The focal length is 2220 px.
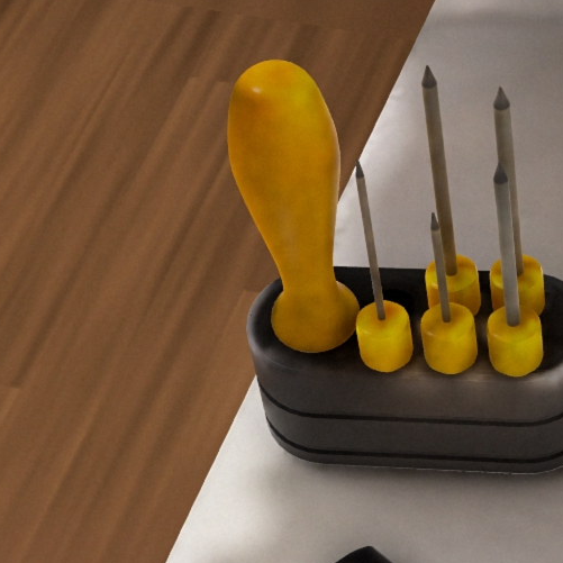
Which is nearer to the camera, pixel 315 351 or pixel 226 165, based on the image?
pixel 315 351

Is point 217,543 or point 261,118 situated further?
point 217,543

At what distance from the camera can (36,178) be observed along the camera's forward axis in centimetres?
179.1

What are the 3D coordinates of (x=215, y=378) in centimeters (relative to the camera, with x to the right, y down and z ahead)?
(-4.9, 7.1, 162.8)

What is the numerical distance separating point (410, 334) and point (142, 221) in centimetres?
113.6

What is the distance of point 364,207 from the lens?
582mm

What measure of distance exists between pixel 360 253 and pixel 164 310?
0.972m

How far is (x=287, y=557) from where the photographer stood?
640mm

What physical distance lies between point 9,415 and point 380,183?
935mm

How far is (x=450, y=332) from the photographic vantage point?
23.97 inches

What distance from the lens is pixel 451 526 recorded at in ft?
2.097

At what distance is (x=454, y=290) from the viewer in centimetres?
62.0

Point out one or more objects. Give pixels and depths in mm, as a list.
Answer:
- large yellow screwdriver [283, 147]: 565 mm
- small yellow screwdriver [445, 334]: 608 mm

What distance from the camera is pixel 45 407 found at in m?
1.629

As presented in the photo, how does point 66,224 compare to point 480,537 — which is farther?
point 66,224

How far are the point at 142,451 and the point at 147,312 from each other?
13.2 cm

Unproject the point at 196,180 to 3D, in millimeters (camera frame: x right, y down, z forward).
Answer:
(-68, -80, 1767)

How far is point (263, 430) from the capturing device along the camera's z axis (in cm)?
67.1
